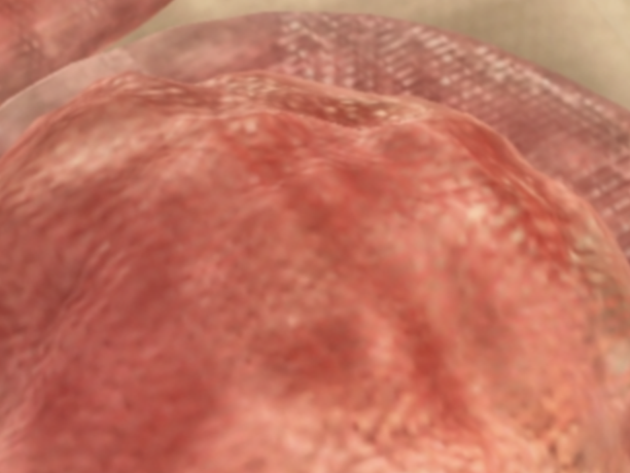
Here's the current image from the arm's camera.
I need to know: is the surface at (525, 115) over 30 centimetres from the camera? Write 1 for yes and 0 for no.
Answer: 0
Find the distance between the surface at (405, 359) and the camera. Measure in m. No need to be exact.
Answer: 0.13 metres
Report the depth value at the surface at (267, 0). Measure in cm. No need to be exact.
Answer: 21 centimetres
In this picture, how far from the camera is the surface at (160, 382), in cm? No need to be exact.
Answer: 12 centimetres
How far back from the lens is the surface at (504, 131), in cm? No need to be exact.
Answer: 20 centimetres
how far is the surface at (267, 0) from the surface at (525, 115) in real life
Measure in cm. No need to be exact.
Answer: 4 centimetres
